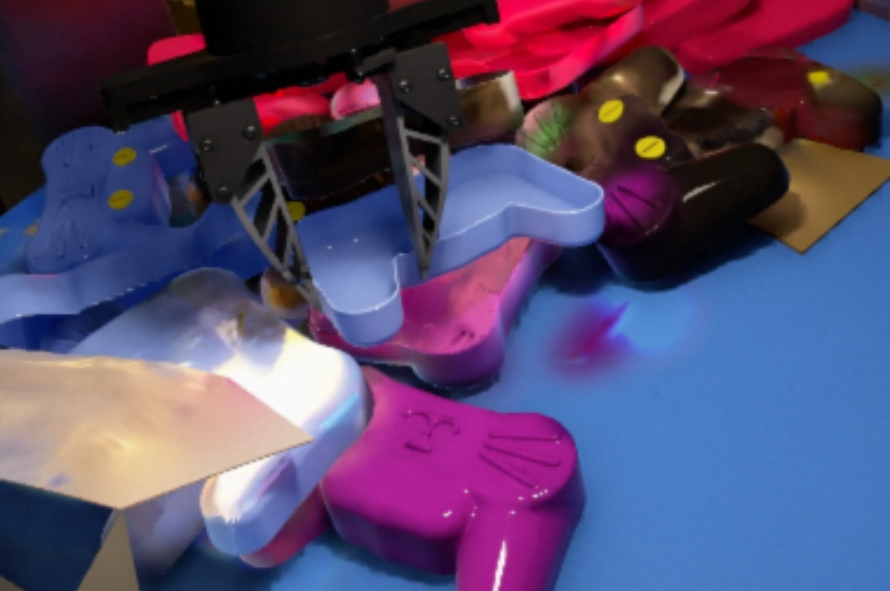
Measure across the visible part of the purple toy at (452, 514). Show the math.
Physical span ~ 8.9 cm
Edge pixels: (335, 462), (563, 563)
Apparent span = sqrt((563 - 335)**2 + (563 - 462)**2) = 249 px
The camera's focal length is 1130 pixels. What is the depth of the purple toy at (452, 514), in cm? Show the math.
Distance = focal length * physical span / apparent span = 1130 * 8.9 / 249 = 40.4 cm
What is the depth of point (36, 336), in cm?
51.1
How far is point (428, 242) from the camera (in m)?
0.429
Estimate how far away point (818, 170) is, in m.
0.538
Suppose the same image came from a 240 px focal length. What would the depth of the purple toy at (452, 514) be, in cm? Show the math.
Distance = focal length * physical span / apparent span = 240 * 8.9 / 249 = 8.6 cm
